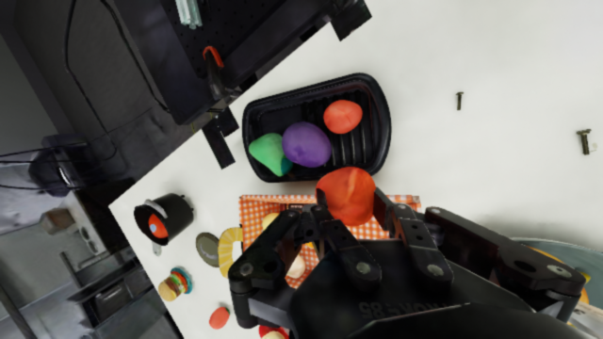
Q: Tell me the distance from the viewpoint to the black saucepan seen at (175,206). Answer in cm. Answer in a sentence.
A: The black saucepan seen at (175,206) lies at roughly 45.2 cm from the camera.
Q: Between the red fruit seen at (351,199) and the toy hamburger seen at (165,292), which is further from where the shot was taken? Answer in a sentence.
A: When the toy hamburger seen at (165,292) and the red fruit seen at (351,199) are compared by camera distance, the farther is the toy hamburger.
